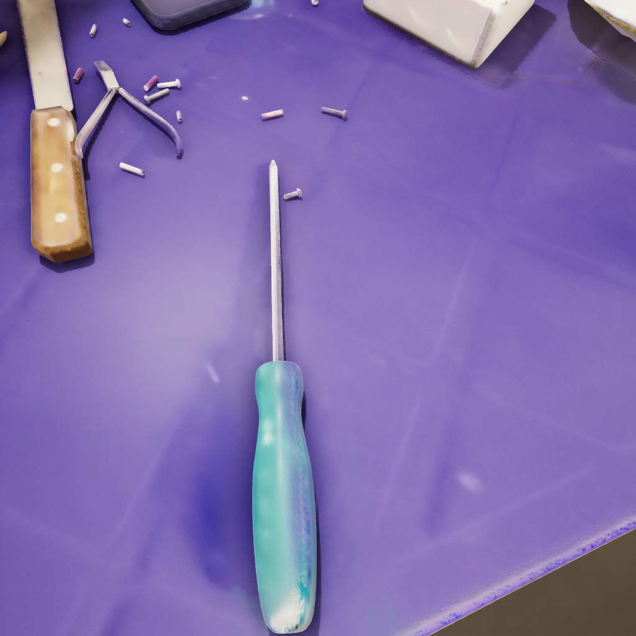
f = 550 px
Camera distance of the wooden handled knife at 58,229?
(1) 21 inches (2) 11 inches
2
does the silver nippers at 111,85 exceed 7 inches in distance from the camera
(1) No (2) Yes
2
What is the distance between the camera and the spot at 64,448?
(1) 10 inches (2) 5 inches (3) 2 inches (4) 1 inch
1
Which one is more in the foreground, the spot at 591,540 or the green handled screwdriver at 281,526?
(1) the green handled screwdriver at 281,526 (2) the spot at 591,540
1
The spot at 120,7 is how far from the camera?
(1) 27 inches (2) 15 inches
2
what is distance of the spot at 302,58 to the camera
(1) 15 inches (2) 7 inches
1
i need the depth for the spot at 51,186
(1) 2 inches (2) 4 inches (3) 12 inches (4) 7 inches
3
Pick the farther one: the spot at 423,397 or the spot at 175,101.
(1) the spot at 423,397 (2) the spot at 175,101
2
